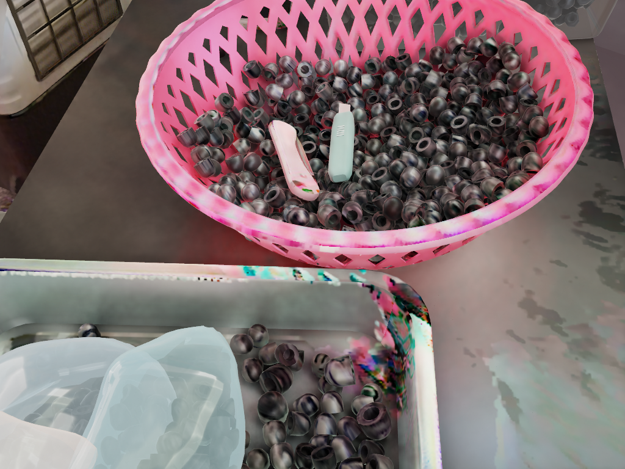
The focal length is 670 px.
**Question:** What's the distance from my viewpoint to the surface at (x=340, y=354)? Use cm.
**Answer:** Roughly 43.4 cm.

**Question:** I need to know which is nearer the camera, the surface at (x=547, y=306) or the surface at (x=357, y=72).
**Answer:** The surface at (x=547, y=306).

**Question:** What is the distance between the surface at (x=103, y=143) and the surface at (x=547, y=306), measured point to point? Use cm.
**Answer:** Roughly 39.1 cm.

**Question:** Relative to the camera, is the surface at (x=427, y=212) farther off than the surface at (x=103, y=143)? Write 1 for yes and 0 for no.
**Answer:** 0

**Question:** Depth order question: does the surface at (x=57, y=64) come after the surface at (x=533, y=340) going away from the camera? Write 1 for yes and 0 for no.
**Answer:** 1

